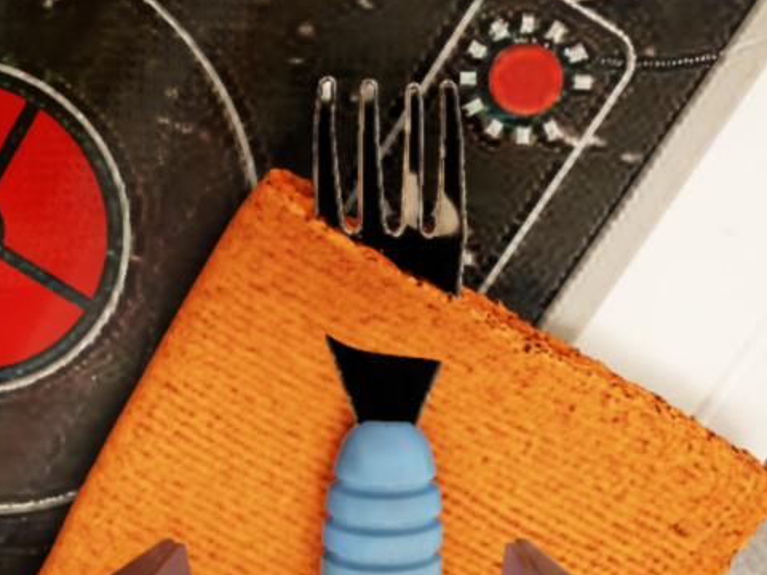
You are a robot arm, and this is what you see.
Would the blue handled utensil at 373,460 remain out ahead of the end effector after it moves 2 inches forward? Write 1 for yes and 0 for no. 0
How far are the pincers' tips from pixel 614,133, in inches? 3.3 inches
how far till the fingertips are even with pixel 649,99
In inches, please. 2.8 inches
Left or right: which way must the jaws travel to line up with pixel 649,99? Right
